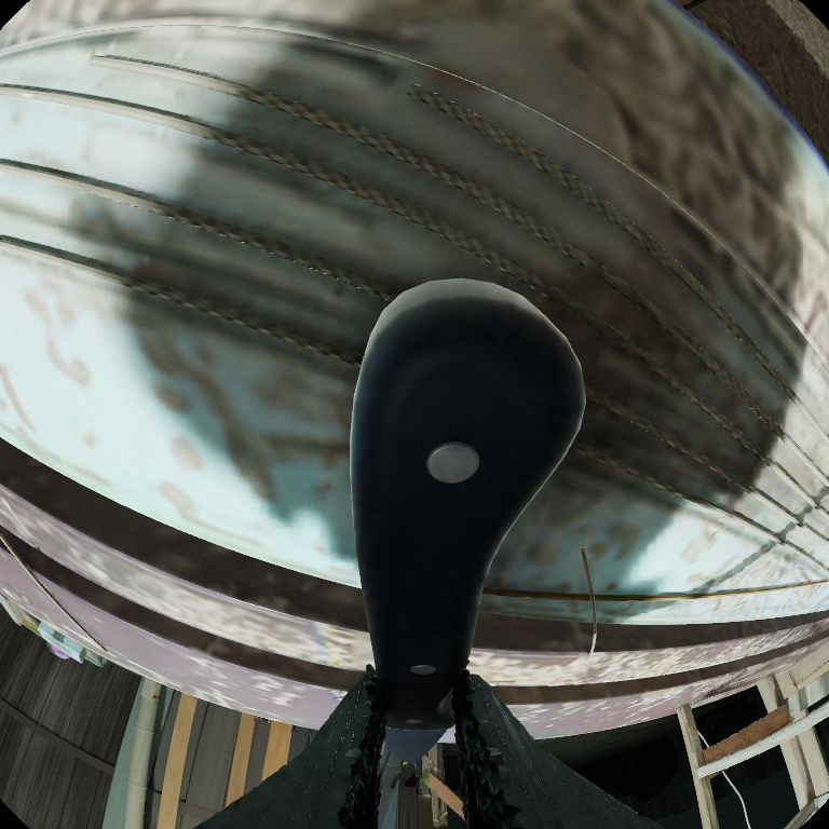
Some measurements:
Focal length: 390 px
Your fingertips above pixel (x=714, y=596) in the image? No.
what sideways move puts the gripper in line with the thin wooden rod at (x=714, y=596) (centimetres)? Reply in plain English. The side offset from the fingertips to the thin wooden rod at (x=714, y=596) works out to 10.0 cm to the right.
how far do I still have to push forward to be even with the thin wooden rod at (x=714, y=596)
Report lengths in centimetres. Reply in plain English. The forward offset of the thin wooden rod at (x=714, y=596) from the gripper's fingertips along the gripper's axis is 2.0 cm.
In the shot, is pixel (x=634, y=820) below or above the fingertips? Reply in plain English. In the shot, pixel (x=634, y=820) is below the fingertips.
